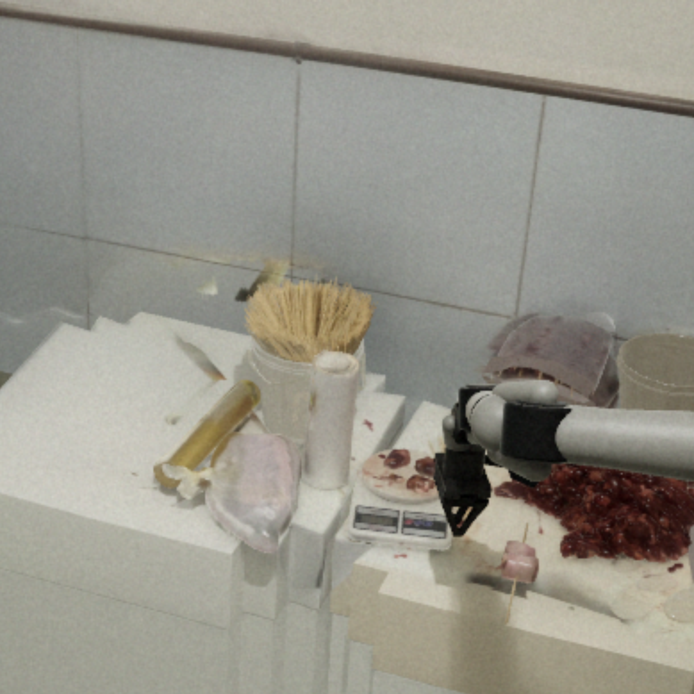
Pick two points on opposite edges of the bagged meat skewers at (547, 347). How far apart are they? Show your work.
True size ~ 17.0 cm
Edges: (507, 339), (606, 360)
Size in pixels = sqrt((606 - 507)**2 + (360 - 339)**2) = 101 px
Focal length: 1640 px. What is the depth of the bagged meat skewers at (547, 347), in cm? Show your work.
Depth = focal length * true size / size in pixels = 1640 * 17.0 / 101 = 276.0 cm
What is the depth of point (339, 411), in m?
2.603
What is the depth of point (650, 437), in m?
1.826
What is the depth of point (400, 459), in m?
2.665
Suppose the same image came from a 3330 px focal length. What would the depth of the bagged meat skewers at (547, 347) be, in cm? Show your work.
Depth = focal length * true size / size in pixels = 3330 * 17.0 / 101 = 560.5 cm
